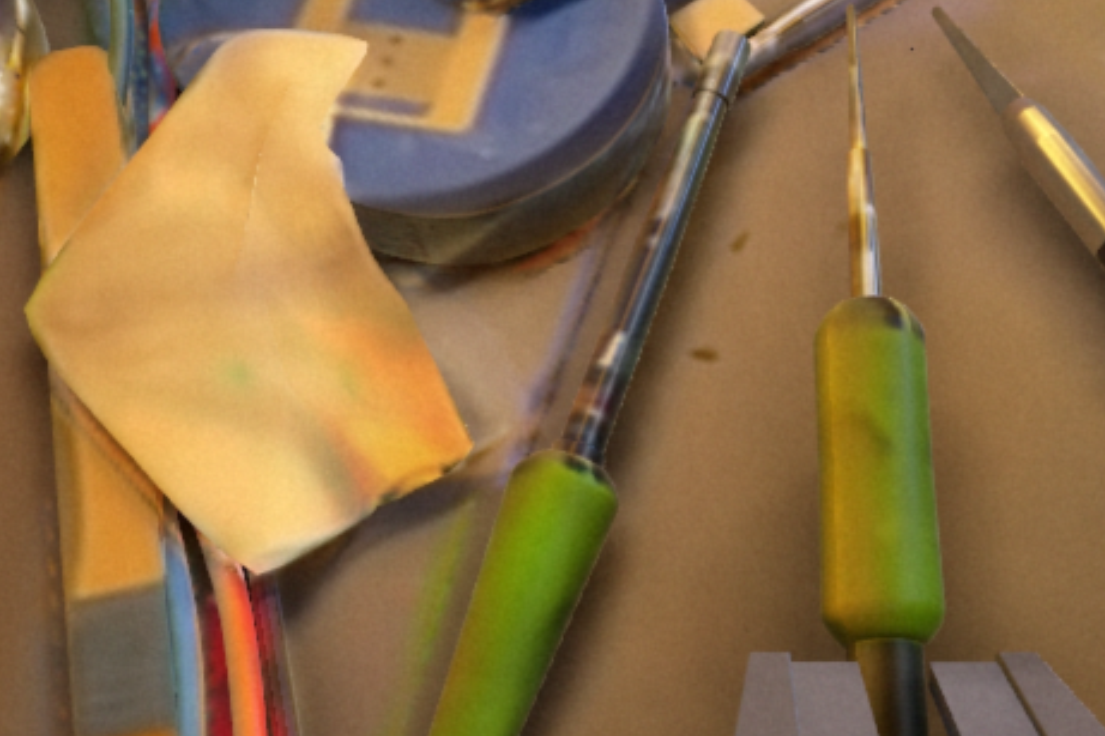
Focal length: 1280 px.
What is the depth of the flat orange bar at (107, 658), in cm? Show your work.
True size ≈ 1.3 cm
Edges: (69, 661), (172, 654)
Size in pixels = √((172 - 69)² + (661 - 654)²) = 103 px
Distance from the camera = focal length × true size / size in pixels = 1280 × 1.3 / 103 = 16.2 cm
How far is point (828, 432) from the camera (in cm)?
15.4
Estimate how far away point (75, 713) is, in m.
0.155
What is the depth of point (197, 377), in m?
0.166
